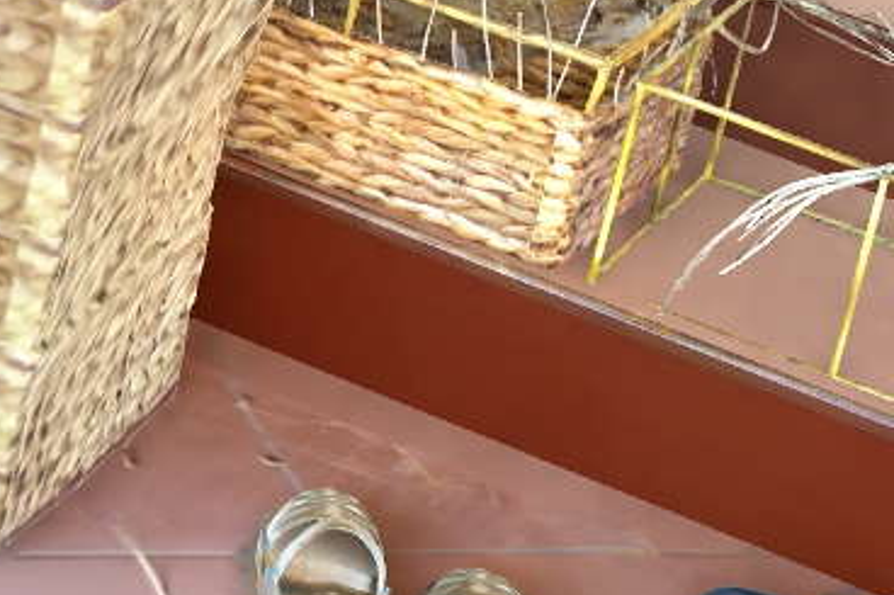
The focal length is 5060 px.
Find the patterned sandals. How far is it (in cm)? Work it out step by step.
Location: (312, 542)
Edge pixels: (257, 576), (385, 576)
Size in pixels = 385 - 257 = 128 px
True size: about 8.9 cm
Distance = focal length * true size / size in pixels = 5060 * 8.9 / 128 = 351.8 cm
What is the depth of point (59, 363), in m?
3.49
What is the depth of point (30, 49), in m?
3.35
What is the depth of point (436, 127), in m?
3.76
